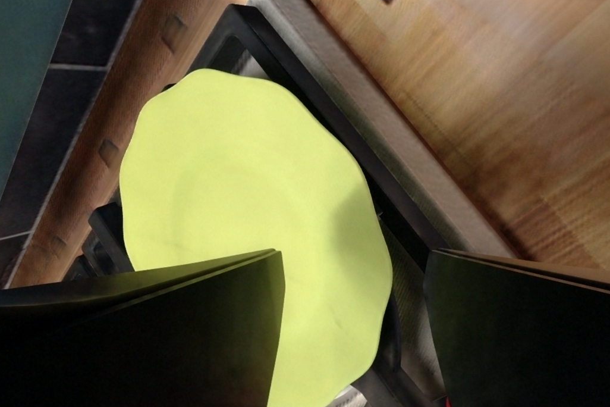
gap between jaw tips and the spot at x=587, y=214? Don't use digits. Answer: sixty-four millimetres
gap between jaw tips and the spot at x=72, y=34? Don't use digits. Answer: one hundred forty-seven millimetres
